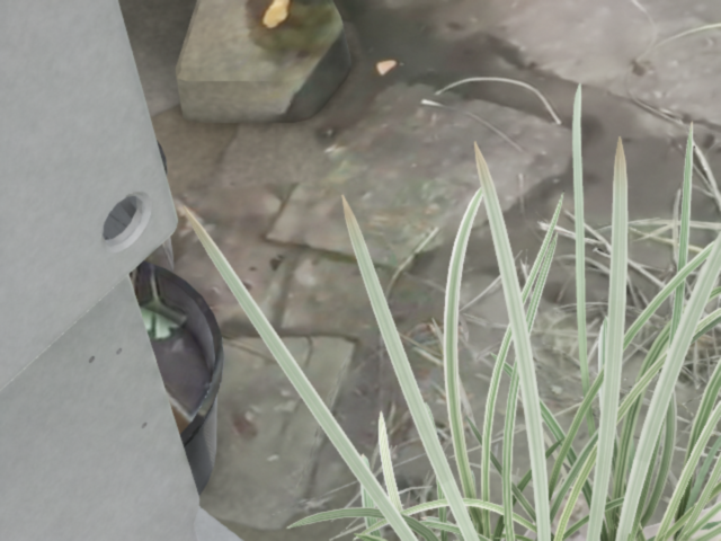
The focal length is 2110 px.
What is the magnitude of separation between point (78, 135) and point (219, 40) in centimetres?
170.0

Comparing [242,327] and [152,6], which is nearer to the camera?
[242,327]

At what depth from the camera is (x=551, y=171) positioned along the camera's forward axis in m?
2.528

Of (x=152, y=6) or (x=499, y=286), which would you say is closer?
(x=499, y=286)

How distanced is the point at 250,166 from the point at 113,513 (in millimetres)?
1377

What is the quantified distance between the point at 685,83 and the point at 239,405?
688 millimetres

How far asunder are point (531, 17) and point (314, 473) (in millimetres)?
704

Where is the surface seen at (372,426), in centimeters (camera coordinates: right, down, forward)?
(1.3, 17.3, 234.3)

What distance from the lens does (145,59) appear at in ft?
8.850

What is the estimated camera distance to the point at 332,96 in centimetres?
263.1

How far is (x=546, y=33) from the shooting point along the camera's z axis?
2.658 metres

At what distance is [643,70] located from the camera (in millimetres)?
2607

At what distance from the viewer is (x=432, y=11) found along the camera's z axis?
2.698m

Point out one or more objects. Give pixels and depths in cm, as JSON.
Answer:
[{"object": "striped grass plant", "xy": [450, 320], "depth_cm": 138.3}]

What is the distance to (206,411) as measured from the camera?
7.084 feet

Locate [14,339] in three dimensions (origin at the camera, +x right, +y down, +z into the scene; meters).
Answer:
(-0.156, 0.031, 0.951)

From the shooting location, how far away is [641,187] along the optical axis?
250.1cm

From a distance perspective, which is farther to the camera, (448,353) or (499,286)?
(499,286)
